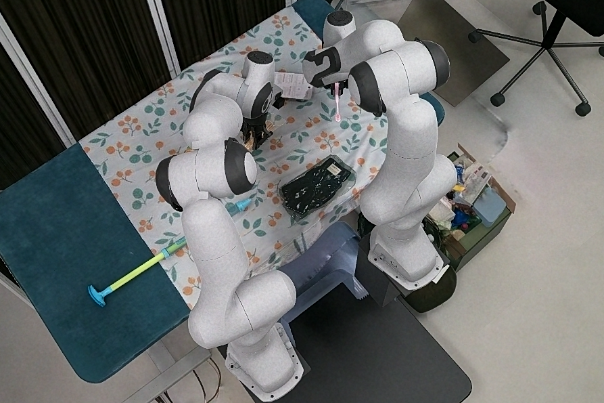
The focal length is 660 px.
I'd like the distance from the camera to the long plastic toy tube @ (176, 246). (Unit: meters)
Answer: 1.92
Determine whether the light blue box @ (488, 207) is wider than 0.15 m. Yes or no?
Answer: No.
